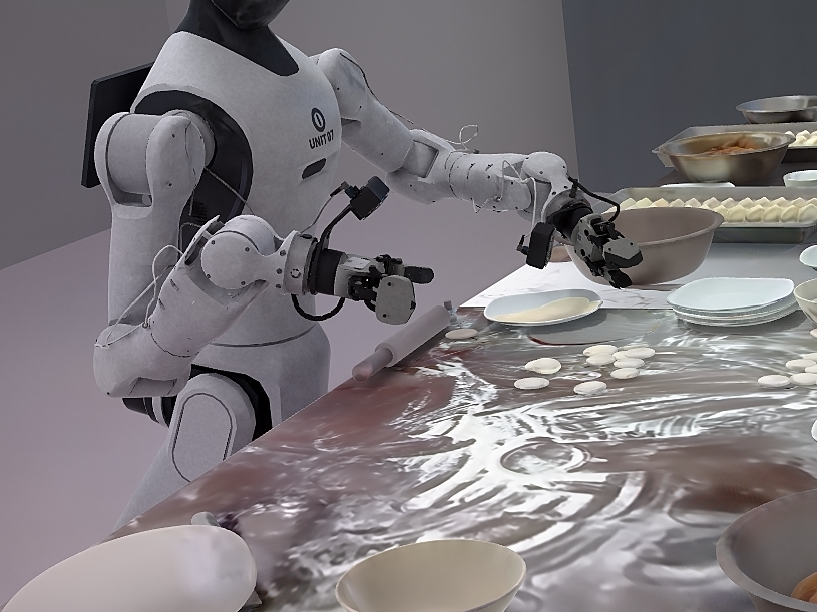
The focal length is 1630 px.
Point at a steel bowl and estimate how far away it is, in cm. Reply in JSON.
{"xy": [746, 155], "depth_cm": 344.1}
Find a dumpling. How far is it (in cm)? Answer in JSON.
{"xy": [792, 211], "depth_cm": 306.8}
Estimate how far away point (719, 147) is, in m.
3.644
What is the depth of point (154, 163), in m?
2.206
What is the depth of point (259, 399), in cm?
252.1
